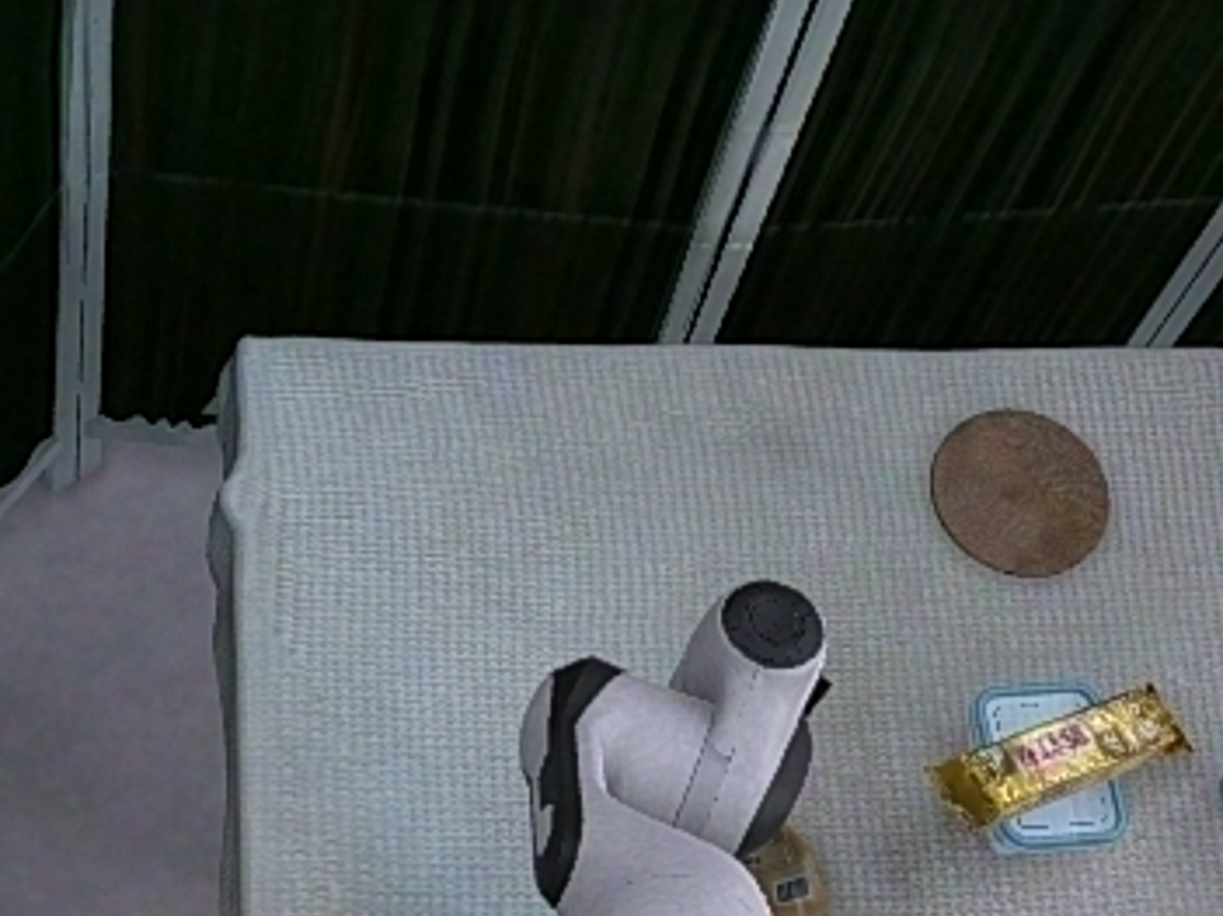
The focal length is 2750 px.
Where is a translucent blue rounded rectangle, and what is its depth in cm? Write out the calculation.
Pixel: (1081, 813)
Edges: (1004, 849), (1125, 806)
Apparent size = √((1125 - 1004)² + (849 - 806)²) = 128 px
Actual size ≈ 11.1 cm
Distance = focal length · actual size / apparent size = 2750 · 11.1 / 128 = 238.5 cm
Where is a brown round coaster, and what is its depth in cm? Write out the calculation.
Pixel: (1005, 503)
Edges: (937, 452), (1104, 535)
Apparent size = √((1104 - 937)² + (535 - 452)²) = 186 px
Actual size ≈ 16.4 cm
Distance = focal length · actual size / apparent size = 2750 · 16.4 / 186 = 242.5 cm
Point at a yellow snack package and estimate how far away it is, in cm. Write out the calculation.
Pixel: (1071, 767)
Edges: (944, 802), (1170, 716)
Apparent size = √((1170 - 944)² + (802 - 716)²) = 242 px
Actual size ≈ 20.5 cm
Distance = focal length · actual size / apparent size = 2750 · 20.5 / 242 = 233.0 cm
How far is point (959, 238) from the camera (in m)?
2.705
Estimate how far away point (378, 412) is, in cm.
238.0
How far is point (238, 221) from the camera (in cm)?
263.5
